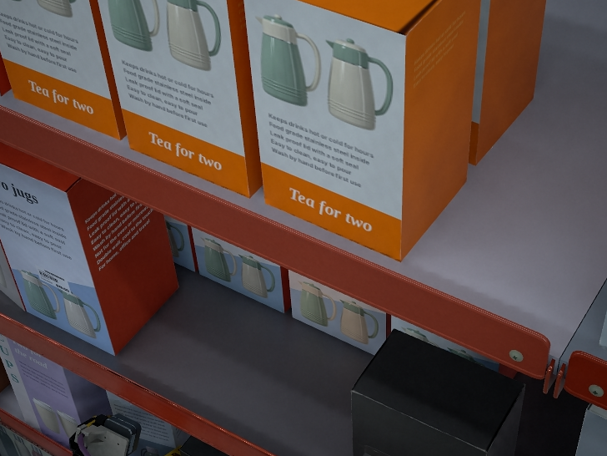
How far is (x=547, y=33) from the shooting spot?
107.0 cm

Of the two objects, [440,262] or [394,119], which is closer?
[394,119]

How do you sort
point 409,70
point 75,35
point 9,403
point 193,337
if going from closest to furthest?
point 409,70 < point 75,35 < point 193,337 < point 9,403

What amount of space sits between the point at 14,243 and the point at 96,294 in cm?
12.1

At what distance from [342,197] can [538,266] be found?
16.8 cm

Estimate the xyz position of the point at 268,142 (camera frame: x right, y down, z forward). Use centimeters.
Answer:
(-2.9, -7.0, 85.3)

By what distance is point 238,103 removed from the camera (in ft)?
2.759

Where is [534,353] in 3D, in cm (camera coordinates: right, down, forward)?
(17.4, 9.4, 77.9)

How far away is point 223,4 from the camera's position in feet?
2.552

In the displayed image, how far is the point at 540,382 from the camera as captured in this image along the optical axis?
47.34 inches

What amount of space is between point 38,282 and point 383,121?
63.2 cm

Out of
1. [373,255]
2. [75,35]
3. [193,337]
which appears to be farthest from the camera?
[193,337]

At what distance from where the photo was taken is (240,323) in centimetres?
129.0

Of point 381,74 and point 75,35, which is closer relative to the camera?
point 381,74

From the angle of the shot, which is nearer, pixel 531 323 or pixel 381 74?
pixel 381 74

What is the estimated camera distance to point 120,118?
3.177ft

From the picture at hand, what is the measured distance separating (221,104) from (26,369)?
717 millimetres

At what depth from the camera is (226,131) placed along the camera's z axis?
87.3 centimetres

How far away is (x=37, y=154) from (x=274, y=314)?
0.405 m

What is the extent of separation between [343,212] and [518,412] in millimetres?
315

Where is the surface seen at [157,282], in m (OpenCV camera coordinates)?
(-0.181, 0.068, 1.286)

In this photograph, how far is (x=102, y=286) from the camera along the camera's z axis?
3.893ft

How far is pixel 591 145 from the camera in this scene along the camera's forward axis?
942 millimetres
